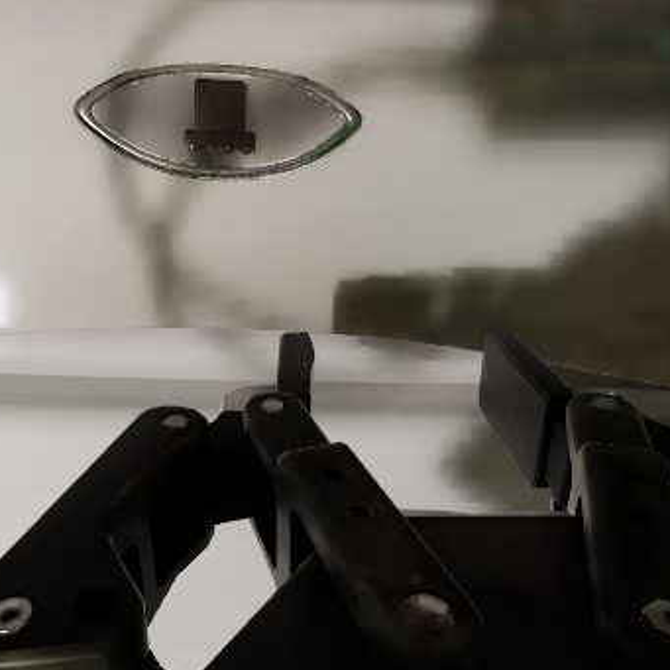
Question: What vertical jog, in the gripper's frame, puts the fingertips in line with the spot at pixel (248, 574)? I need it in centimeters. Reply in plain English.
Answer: 13.7 cm down.

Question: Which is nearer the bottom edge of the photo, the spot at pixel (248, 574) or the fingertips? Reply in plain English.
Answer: The spot at pixel (248, 574) is nearer the bottom of the photo than the fingertips.

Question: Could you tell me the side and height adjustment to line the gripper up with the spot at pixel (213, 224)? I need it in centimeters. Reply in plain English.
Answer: 5.4 cm to the left and 2.3 cm up, then it's aligned.

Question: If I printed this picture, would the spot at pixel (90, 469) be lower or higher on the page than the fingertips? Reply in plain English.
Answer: The spot at pixel (90, 469) is lower in the picture.

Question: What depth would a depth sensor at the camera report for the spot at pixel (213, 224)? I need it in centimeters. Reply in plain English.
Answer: Roughly 21.6 cm from the viewpoint.

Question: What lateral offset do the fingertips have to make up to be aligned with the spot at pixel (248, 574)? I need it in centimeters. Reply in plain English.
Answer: From here, 4.2 cm to the left.

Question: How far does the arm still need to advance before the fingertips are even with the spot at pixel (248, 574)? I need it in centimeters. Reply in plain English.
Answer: That'd be 6.7 cm.

